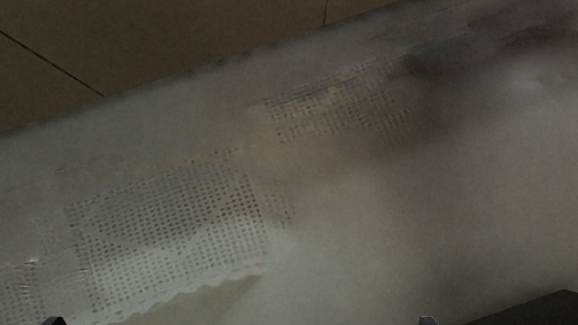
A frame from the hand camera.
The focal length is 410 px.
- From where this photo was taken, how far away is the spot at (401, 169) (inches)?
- Approximately 35.6 inches
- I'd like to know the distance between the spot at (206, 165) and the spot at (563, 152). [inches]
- Approximately 31.1 inches
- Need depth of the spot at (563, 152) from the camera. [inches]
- Approximately 35.6 inches
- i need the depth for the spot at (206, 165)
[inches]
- Approximately 35.9 inches
